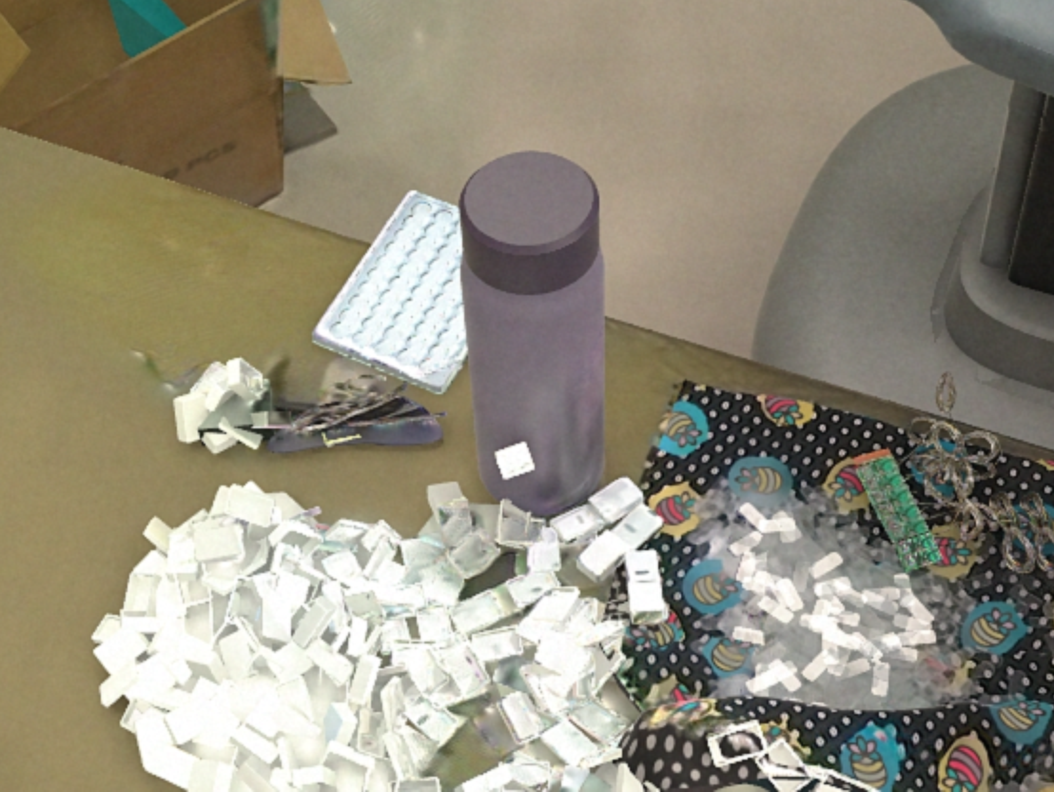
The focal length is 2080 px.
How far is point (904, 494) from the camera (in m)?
1.165
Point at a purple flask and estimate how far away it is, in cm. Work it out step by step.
Pixel: (546, 364)
Edges: (470, 386), (604, 378)
Size in pixels = √((604 − 470)² + (386 − 378)²) = 134 px
Actual size ≈ 7.2 cm
Distance from the camera = focal length × actual size ÷ size in pixels = 2080 × 7.2 ÷ 134 = 111.8 cm
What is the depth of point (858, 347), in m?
1.768
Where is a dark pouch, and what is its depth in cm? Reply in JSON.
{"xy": [406, 415], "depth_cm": 123.9}
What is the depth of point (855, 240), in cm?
183.2
